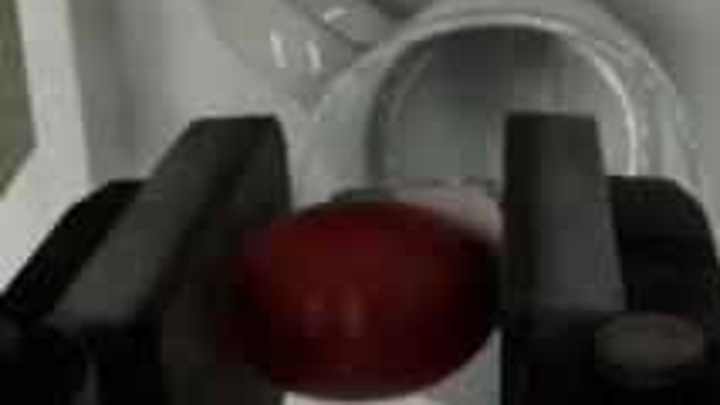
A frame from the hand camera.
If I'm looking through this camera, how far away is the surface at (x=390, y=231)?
Depth: 8.7 centimetres.
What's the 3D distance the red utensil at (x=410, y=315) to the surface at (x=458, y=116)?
I'd say 28.3 centimetres.
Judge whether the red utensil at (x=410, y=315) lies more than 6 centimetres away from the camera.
yes
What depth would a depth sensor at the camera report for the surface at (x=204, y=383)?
The camera is 8.8 centimetres from the surface at (x=204, y=383).
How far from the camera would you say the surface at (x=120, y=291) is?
It's 8.4 centimetres away.
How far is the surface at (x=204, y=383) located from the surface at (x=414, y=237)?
1.5 centimetres or so.
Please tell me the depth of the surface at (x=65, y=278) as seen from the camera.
It's roughly 9.5 centimetres from the lens.
